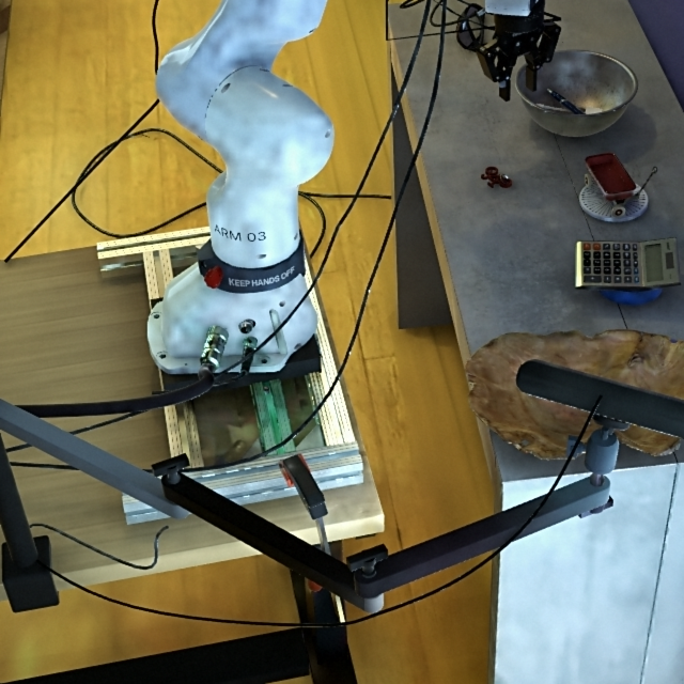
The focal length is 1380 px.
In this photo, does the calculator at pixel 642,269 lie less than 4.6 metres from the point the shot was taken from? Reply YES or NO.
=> YES
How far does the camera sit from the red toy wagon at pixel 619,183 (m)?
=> 2.10 metres
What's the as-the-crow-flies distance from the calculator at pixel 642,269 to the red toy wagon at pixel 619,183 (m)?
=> 0.21 metres
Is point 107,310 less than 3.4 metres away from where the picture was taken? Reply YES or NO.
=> YES
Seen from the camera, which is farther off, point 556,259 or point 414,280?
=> point 414,280
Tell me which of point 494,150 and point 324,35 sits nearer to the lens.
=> point 494,150
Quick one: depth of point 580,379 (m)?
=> 1.19 metres
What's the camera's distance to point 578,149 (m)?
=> 2.23 metres
